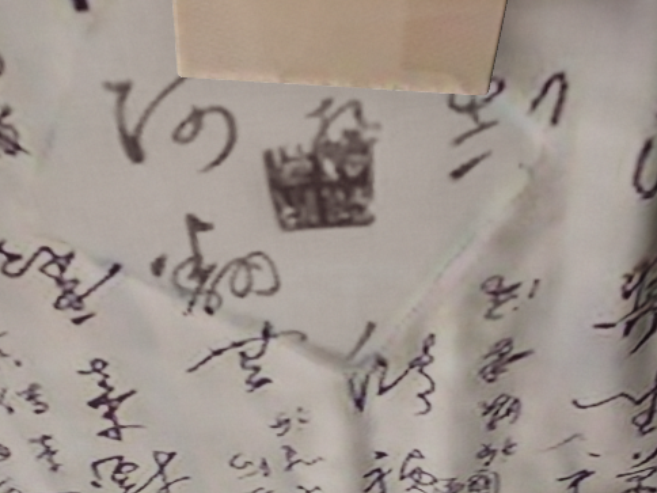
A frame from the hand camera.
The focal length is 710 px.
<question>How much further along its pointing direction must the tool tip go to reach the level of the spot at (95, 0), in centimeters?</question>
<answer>11.4 cm</answer>
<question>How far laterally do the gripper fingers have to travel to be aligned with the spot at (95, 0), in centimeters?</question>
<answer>4.2 cm left</answer>
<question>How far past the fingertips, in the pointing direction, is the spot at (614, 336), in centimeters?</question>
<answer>10.8 cm</answer>
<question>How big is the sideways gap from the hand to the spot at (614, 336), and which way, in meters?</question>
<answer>0.116 m right</answer>
